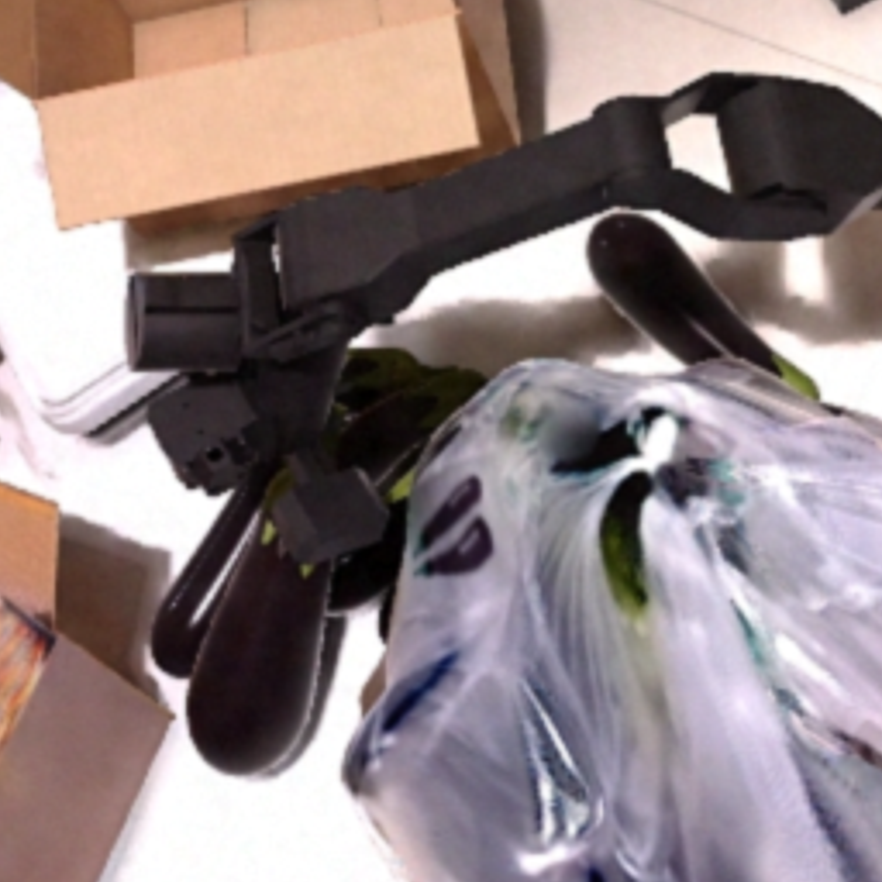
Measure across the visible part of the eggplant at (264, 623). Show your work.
Actual size ≈ 7.2 cm
Edges: (217, 608), (319, 642)
Size in pixels = sqrt((319 - 217)^2 + (642 - 608)^2) = 108 px
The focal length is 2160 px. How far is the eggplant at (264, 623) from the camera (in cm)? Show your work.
Depth = focal length * actual size / size in pixels = 2160 * 7.2 / 108 = 144.0 cm
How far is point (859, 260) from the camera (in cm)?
153.4
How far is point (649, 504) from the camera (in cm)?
124.1
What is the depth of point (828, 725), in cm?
115.2
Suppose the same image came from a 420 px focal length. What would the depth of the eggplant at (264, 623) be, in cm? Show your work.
Depth = focal length * actual size / size in pixels = 420 * 7.2 / 108 = 28.0 cm
